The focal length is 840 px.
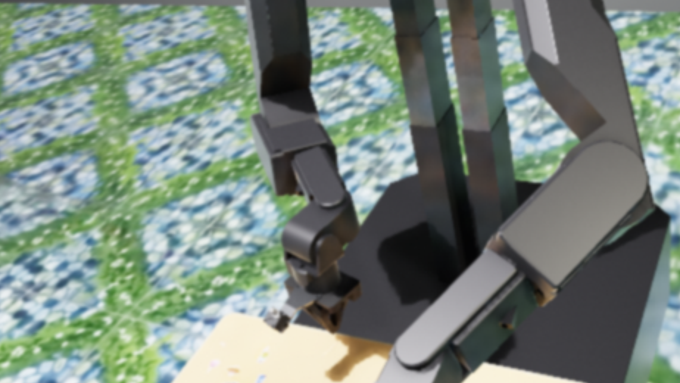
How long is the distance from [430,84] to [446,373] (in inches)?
24.42

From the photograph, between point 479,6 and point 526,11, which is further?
point 479,6

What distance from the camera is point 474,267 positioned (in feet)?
2.812

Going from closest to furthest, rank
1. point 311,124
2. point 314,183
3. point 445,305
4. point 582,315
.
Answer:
point 445,305
point 314,183
point 311,124
point 582,315

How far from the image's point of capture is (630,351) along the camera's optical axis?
1.364 metres

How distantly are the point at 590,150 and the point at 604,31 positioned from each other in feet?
0.494

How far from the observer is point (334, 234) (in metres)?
1.185

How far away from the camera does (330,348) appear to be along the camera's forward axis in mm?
1312

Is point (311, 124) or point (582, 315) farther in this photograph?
point (582, 315)

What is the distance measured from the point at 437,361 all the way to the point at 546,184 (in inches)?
8.17

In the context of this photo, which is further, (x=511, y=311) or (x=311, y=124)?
(x=311, y=124)

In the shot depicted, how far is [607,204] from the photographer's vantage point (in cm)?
83.5

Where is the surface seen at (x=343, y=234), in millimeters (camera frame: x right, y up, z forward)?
(5, -62, 1199)

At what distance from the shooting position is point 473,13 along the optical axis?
122.5cm

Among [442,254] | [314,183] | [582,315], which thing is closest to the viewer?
[314,183]

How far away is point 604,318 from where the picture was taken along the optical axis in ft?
4.700

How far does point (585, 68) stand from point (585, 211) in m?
0.168

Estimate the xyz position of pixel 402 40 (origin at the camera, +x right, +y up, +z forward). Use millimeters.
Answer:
(97, 235, 1307)

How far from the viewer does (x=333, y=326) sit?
1279 mm

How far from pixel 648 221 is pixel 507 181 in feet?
1.194

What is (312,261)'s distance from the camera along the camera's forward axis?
1.167 m

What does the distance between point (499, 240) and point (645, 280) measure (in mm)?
758

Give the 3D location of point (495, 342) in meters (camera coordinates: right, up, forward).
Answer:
(0.159, -0.154, 0.860)
